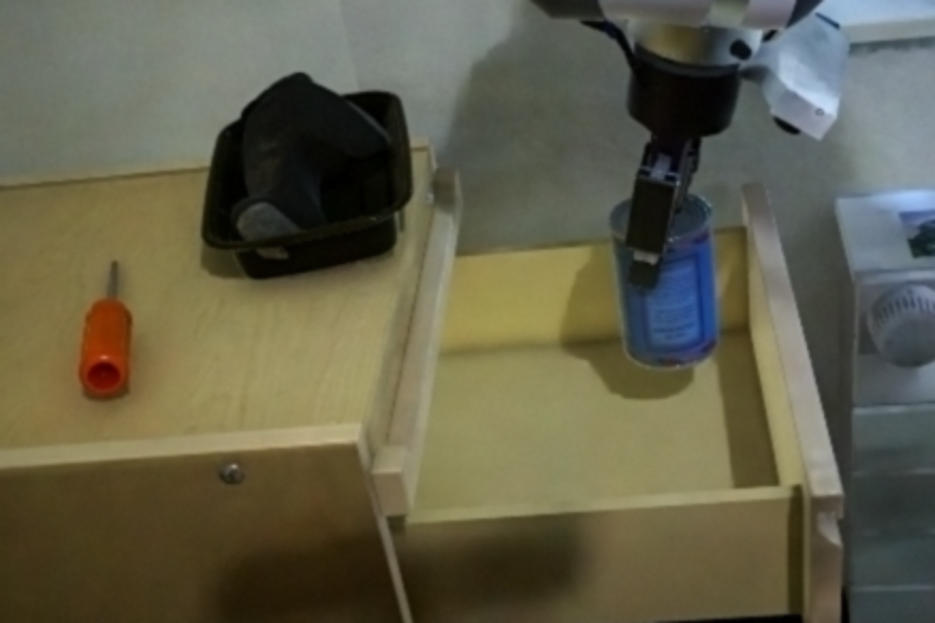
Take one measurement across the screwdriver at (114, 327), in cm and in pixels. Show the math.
Actual span ≈ 3.0 cm
Endpoints: (85, 326), (132, 329)
Apparent span = √((132 − 85)² + (329 − 326)²) = 47 px
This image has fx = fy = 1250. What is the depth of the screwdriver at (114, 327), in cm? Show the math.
Depth = focal length × actual span ÷ apparent span = 1250 × 3.0 ÷ 47 = 79.8 cm
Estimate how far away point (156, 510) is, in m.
0.75
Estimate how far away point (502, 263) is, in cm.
105.6
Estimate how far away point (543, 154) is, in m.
1.14
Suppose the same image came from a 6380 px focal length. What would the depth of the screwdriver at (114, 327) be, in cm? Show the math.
Depth = focal length × actual span ÷ apparent span = 6380 × 3.0 ÷ 47 = 407.2 cm
